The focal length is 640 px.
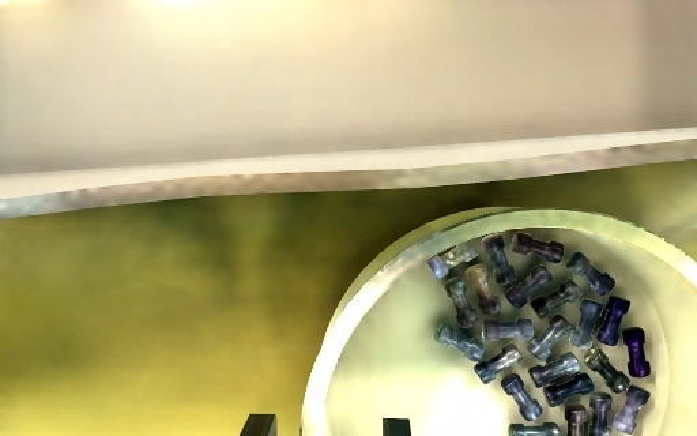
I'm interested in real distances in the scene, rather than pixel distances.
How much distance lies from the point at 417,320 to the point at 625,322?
6.7 centimetres

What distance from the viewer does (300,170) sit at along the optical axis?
0.416ft

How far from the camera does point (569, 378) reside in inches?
8.21

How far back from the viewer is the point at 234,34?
0.184 meters

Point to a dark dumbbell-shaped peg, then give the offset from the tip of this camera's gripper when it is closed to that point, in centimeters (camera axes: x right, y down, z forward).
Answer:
(618, 386), offset (9.0, -0.5, 4.3)

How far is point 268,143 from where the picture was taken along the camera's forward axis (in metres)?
0.188

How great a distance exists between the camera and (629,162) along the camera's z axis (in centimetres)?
12.6

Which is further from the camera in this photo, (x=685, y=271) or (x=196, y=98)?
(x=196, y=98)

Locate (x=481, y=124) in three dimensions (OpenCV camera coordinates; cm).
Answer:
(3.9, -2.8, 18.9)

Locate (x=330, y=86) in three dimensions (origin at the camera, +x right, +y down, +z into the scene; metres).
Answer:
(-0.005, -0.038, 0.186)

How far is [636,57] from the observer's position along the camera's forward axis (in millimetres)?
189

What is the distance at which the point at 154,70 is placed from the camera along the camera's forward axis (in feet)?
0.604

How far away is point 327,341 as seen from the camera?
6.31 inches

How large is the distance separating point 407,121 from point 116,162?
0.086 m

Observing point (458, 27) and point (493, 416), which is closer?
point (458, 27)

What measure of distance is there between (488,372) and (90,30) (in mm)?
156

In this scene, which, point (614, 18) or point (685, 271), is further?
point (614, 18)
